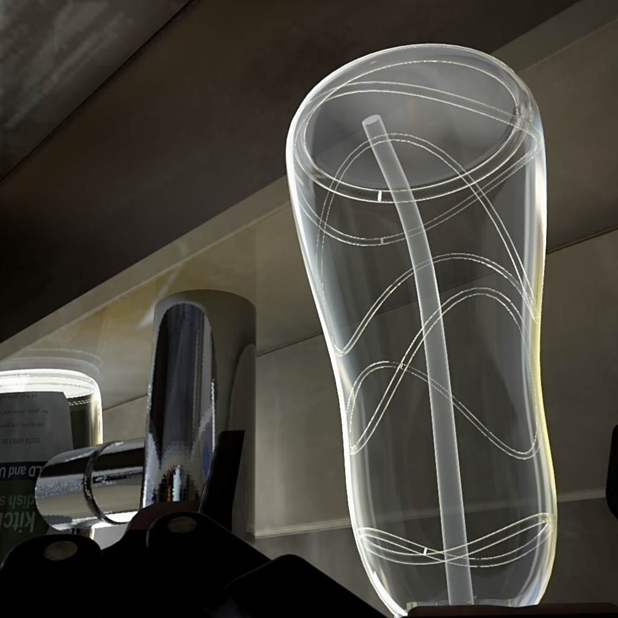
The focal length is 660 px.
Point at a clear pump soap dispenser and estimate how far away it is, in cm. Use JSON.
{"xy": [441, 484], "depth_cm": 13.7}
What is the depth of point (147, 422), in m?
0.296
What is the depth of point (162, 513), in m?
0.122
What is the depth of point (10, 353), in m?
0.384
